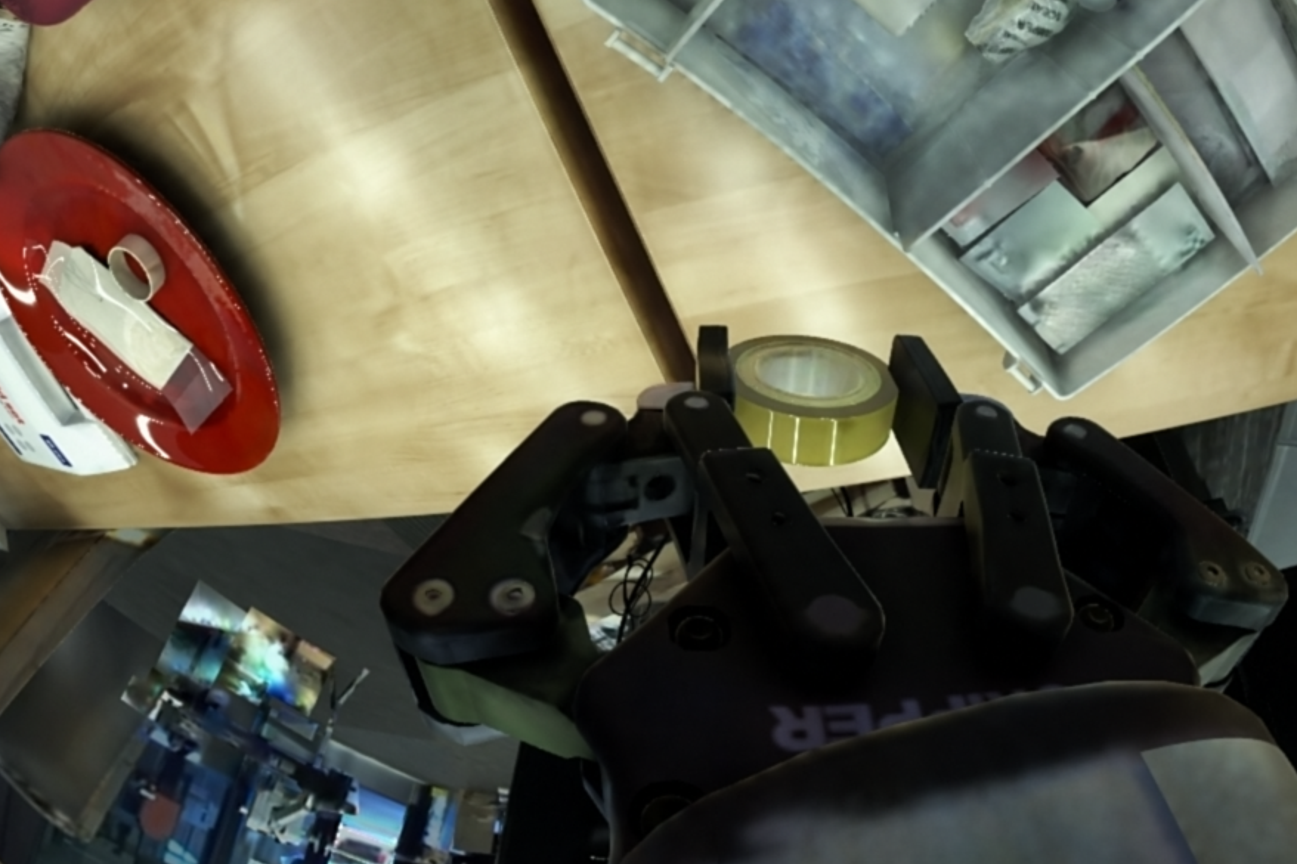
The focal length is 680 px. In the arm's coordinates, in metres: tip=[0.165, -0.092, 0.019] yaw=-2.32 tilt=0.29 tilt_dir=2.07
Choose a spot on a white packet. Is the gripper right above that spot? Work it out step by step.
White packet: at (152, 349)
Going straight down, the gripper lands at: (799, 187)
Offset right in the image ≈ -0.364 m
Offset up in the image ≈ -0.105 m
Image right, in the arm's axes = (cos(yaw), sin(yaw)) = (cos(-2.32), sin(-2.32)) = (-0.681, -0.732)
Image up, in the arm's axes = (-sin(yaw), cos(yaw)) = (0.732, -0.681)
Move = offset right × image right + offset up × image up = -0.364 × (-0.681, -0.732) + (-0.105) × (0.732, -0.681) = (0.171, 0.338) m
New position = tip + move = (0.165, -0.092) + (0.171, 0.338) = (0.336, 0.246) m
Length of the move = √(0.171² + 0.338²) = 0.379 m
Lined up (within 0.02 m)? 0.379 ≥ 0.02, so no
